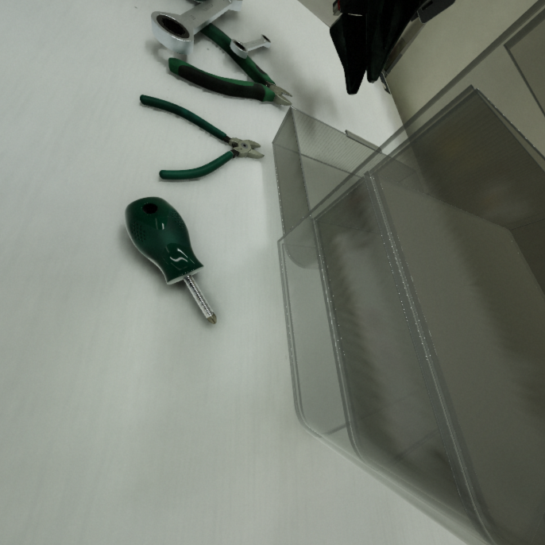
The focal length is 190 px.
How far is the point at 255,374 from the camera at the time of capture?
159 millimetres

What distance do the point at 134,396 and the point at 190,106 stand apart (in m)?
0.268

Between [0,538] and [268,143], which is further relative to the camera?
[268,143]

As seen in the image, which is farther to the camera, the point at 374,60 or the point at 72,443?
the point at 374,60

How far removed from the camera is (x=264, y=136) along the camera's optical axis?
0.241m

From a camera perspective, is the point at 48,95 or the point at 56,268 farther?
the point at 48,95

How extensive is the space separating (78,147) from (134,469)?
0.720 ft

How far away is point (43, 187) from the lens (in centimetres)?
13.3

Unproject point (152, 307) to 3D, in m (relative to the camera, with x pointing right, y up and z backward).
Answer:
(-0.084, -0.023, -0.142)

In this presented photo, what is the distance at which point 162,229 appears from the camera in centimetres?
12.5

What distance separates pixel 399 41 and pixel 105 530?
1027 millimetres

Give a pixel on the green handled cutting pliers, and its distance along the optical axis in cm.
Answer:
(267, 85), 25.9 cm

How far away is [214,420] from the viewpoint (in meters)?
0.140

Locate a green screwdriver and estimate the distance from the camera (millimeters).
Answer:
[157,229], 124 millimeters

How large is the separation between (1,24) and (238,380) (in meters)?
0.333

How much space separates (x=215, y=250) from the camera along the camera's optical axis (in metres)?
0.172

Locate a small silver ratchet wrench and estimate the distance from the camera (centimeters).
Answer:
(241, 50), 23.0 centimeters

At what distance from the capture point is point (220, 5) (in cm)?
24.6

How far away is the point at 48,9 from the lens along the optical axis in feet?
0.542

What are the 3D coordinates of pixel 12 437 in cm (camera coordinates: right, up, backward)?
(-12.5, -7.8, -10.5)

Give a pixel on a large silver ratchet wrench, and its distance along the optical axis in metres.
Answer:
[180,32], 0.196 metres
